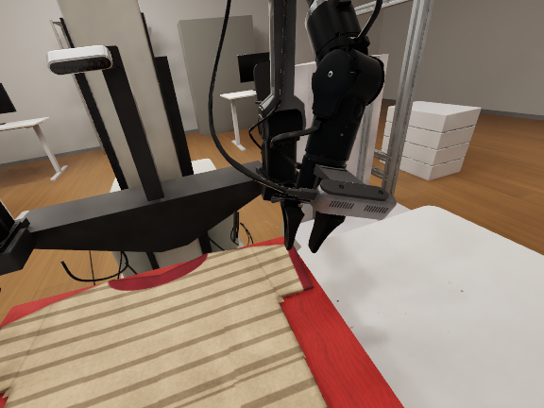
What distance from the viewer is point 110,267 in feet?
5.35

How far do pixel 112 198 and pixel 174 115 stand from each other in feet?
0.93

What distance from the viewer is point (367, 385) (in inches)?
9.83

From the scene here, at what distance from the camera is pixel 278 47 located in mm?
458

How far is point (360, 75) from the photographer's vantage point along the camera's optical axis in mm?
270

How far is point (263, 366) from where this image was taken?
0.26 metres

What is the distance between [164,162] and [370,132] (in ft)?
3.65

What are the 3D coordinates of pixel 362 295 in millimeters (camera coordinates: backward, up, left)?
(-466, -165, -160)

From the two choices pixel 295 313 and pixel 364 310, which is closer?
pixel 295 313

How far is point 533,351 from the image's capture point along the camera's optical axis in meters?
0.38

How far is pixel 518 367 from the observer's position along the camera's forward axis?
1.176 feet

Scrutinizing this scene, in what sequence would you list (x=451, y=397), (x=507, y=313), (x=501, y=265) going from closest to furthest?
1. (x=451, y=397)
2. (x=507, y=313)
3. (x=501, y=265)

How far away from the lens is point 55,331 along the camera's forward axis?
0.30 meters

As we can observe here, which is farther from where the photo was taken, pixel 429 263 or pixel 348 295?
pixel 429 263

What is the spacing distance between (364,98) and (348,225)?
104.1 cm

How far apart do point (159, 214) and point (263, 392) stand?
46.8 cm

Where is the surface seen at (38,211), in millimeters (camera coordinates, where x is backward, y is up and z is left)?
(-569, -18, 584)
